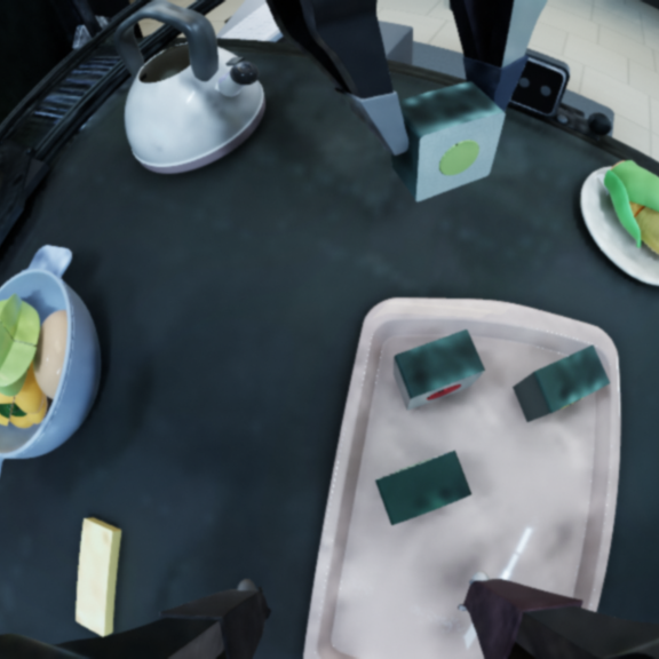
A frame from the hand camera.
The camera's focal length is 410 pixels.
1. Could you work out how far sideways the hand needs to shift to line up with the toy vegetable located at 649,195 (metres)? Tell me briefly.
0.182 m to the right, approximately.
2. In the gripper's frame, what is the left/right and up/down move toward the dark green block located at 438,160 (metres)? Answer in a sentence.
0.028 m to the right and 0.140 m up should do it.
3. How far are the tips of the gripper jaws from the spot at pixel 636,351 (metres)? Tell me briefly.
The gap is 0.215 m.
4. Is the toy vegetable located at 649,195 beyond where the jaws end up after a 0.05 m advance along their pointing direction?
Yes.
